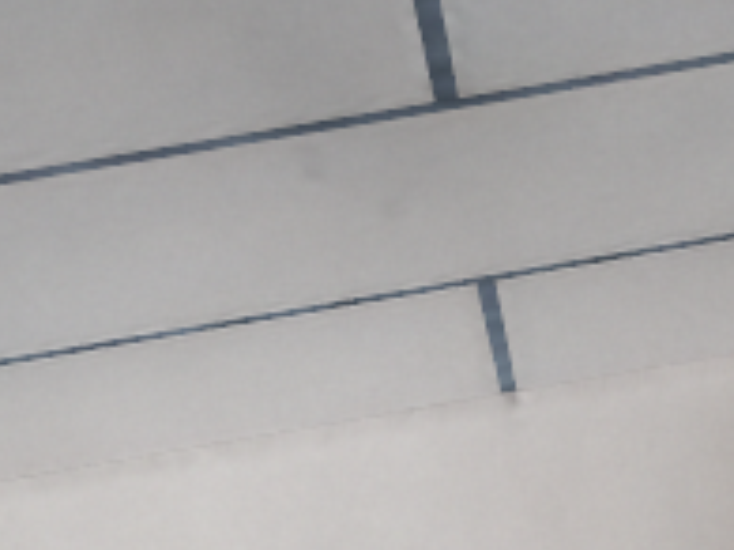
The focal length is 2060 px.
Input: From the camera, how far is the spot at pixel (x=585, y=540)?
A: 4.5 inches
B: 8.3 inches
Output: B: 8.3 inches
Input: whats closer to the camera the spot at pixel (x=525, y=62) or the spot at pixel (x=182, y=412)
A: the spot at pixel (x=182, y=412)
B: the spot at pixel (x=525, y=62)
Output: B: the spot at pixel (x=525, y=62)
Input: How far apart, point to point, are the spot at pixel (x=182, y=412) and the spot at pixel (x=536, y=141)?
A: 1.6 inches
B: 2.5 inches
Output: B: 2.5 inches
Input: With the spot at pixel (x=551, y=20) as zero, what's the depth of the spot at pixel (x=50, y=265)?
A: 2.5 inches
B: 1.1 inches
C: 1.7 inches
D: 3.8 inches
Output: B: 1.1 inches
Input: Judge whether the spot at pixel (x=660, y=137) lies more than 10 inches away from the camera.
A: No
B: Yes
Output: A: No
